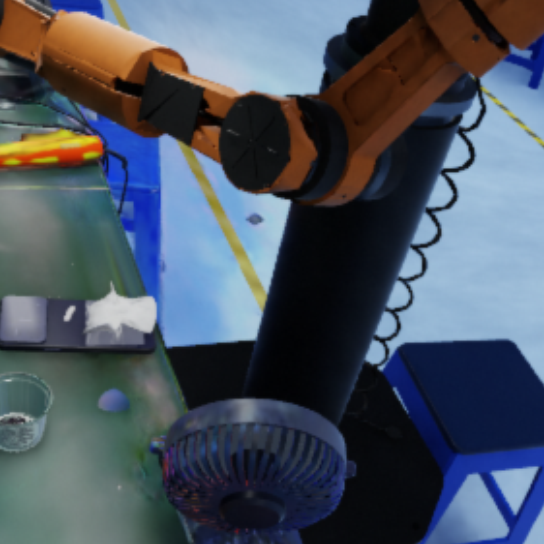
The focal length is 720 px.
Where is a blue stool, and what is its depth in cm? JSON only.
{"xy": [484, 395], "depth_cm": 133.5}
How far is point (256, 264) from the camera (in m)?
2.176
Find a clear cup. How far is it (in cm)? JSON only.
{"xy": [12, 390], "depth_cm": 67.1}
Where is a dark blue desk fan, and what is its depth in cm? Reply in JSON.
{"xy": [239, 463], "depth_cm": 51.8}
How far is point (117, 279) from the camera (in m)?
0.862
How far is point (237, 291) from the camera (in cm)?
206.1
